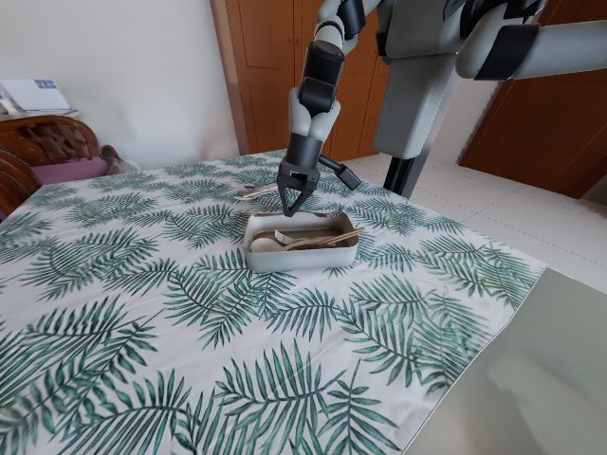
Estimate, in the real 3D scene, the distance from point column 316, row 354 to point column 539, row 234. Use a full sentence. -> The segment joining point column 316, row 354 and point column 539, row 234 has a length of 198.1 cm.
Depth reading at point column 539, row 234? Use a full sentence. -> Point column 539, row 234 lies at roughly 129.0 cm from the camera.
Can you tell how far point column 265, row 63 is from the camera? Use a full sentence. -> Point column 265, row 63 lies at roughly 145.1 cm from the camera.
